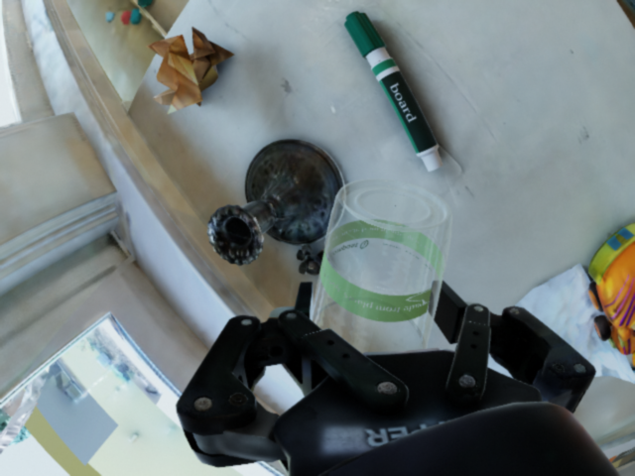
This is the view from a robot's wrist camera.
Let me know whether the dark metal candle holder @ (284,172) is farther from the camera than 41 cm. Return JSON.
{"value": false}

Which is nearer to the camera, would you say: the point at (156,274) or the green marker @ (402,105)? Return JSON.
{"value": "green marker @ (402,105)"}

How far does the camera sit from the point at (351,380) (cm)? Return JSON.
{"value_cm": 7}

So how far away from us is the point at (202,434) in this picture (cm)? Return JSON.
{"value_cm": 6}

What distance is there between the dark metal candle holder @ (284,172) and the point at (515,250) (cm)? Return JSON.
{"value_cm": 20}

